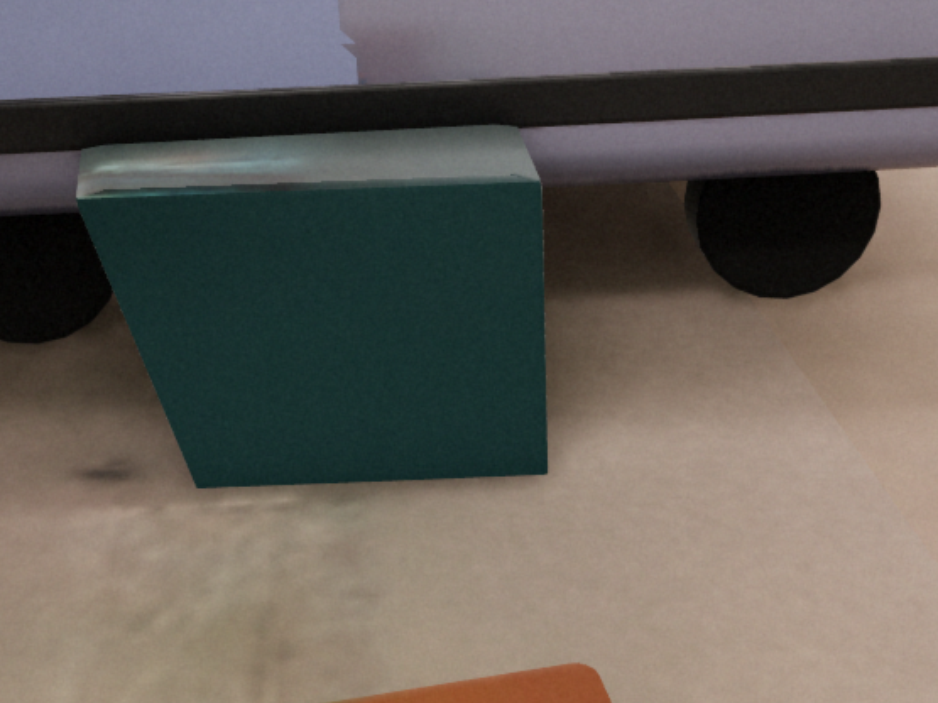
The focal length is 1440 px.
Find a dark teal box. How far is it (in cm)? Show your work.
Position in the image: (301, 372)
Edges: (123, 316), (543, 298)
Size in pixels = √((543 - 123)² + (316 - 298)²) = 420 px
Physical size ≈ 21.0 cm
Distance from the camera = focal length · physical size / size in pixels = 1440 · 21.0 / 420 = 72.0 cm
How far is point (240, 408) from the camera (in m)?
0.730
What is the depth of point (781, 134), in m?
0.819
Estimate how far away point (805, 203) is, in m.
0.907
